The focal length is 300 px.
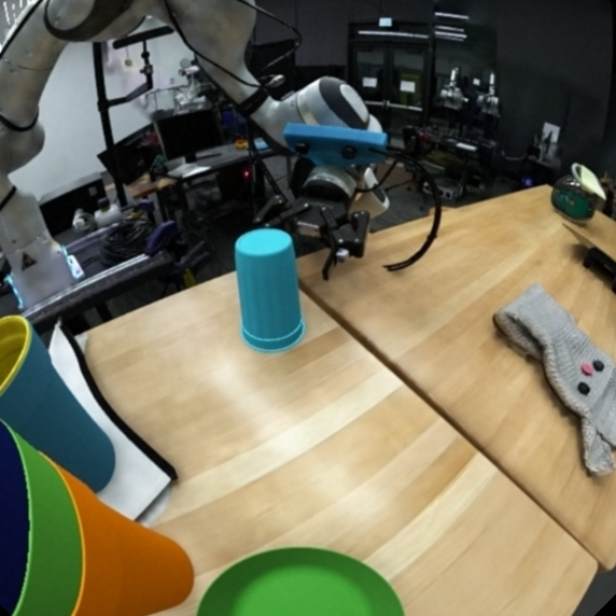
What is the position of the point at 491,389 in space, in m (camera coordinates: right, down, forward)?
(0.199, 0.089, 0.271)

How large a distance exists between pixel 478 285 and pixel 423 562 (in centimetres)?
38.8

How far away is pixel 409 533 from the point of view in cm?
17.3

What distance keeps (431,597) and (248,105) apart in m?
0.618

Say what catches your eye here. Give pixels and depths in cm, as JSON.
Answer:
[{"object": "orange cup", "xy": [130, 584], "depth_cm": 7.0}, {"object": "grey knitted animal", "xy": [602, 387], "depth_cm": 22.8}, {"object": "green cup", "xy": [60, 509], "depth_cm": 5.5}]

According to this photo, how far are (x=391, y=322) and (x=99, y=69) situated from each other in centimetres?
102.7

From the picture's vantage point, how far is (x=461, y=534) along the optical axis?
16.5cm

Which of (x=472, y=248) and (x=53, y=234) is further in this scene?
(x=53, y=234)

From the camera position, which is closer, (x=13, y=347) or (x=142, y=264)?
(x=13, y=347)

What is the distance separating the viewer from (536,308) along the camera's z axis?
1.048ft

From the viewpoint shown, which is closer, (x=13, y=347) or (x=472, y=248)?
(x=13, y=347)

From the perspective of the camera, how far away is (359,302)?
15.08 inches

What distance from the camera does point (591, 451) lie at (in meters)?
0.181

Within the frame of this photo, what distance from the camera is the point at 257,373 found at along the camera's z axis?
29.7 centimetres

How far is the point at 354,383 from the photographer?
286 millimetres

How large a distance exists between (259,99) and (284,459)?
19.47 inches

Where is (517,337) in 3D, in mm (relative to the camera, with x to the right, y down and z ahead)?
(261, 38, 305)

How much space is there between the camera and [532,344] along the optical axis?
0.945 ft
